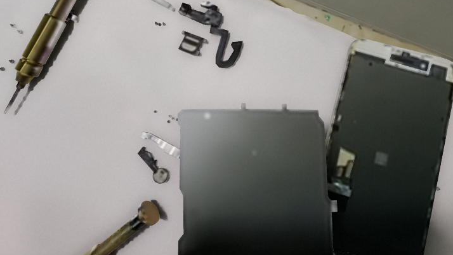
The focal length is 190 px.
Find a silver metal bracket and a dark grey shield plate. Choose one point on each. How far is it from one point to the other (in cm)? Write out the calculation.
Silver metal bracket: at (169, 148), depth ≈ 13.0 cm
Dark grey shield plate: at (231, 219), depth ≈ 8.6 cm
Gap in the image plane ≈ 5.1 cm
Depth gap = 13.0 - 8.6 = 4.4 cm
Total distance = sqrt(gap in the image plane^2 + depth gap^2) = sqrt(5.1^2 + 4.4^2) = 6.7 cm
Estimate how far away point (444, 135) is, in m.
0.129
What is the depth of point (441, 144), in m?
0.128
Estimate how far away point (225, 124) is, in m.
0.089
